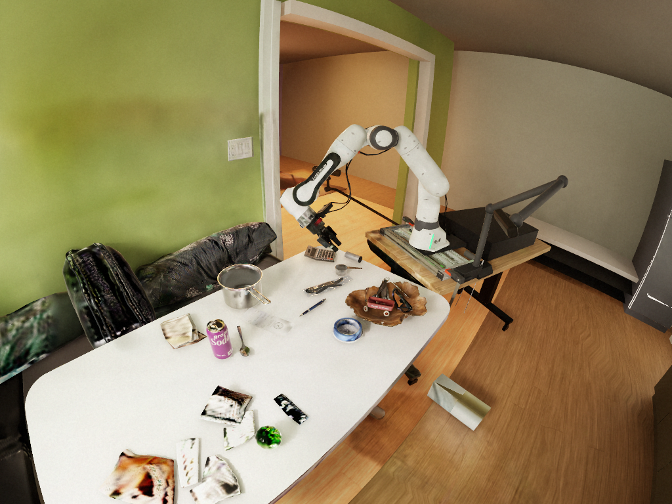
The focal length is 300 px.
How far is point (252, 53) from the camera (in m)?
1.407
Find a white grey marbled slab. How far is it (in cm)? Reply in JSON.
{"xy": [217, 470], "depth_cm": 51.0}
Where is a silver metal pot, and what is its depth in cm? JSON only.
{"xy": [234, 281], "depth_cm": 114.6}
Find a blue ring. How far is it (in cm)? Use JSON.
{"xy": [337, 333], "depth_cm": 93.3}
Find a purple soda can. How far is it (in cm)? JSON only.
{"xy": [216, 335], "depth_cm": 77.7}
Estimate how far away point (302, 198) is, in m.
1.175
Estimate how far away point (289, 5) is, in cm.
132.9
